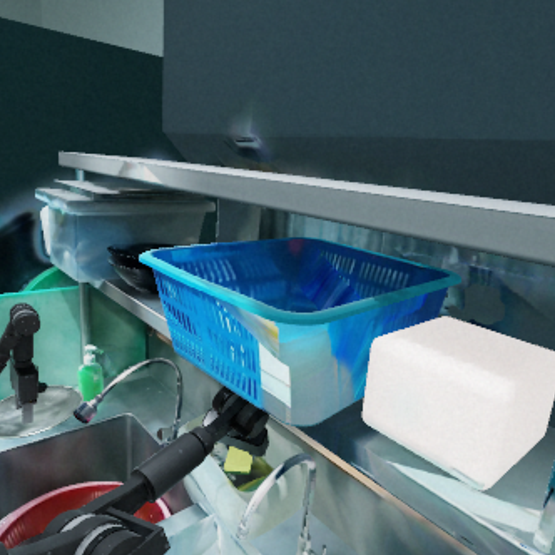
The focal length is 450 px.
[INFO] true width of the white box at (x=437, y=370): 0.239 m
[INFO] farther object (the blue plastic basket at (x=261, y=338) | the tap spout at (x=86, y=412)): the tap spout
[INFO] distance camera to the white box at (x=437, y=370): 0.504 m
